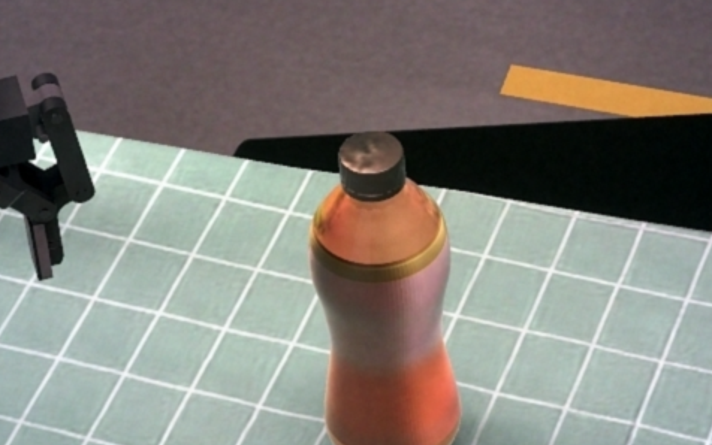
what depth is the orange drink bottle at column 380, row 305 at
Its depth is about 1.39 m.
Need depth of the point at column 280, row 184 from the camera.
Roughly 1.66 m from the viewpoint.
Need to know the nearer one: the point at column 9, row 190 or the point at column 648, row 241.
Should be the point at column 9, row 190.
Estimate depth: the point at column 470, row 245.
Looks like 1.62 m.
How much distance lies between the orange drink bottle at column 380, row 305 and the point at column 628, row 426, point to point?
0.19 m
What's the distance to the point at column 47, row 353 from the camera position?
Its depth is about 1.58 m.
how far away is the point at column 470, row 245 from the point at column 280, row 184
~0.12 m
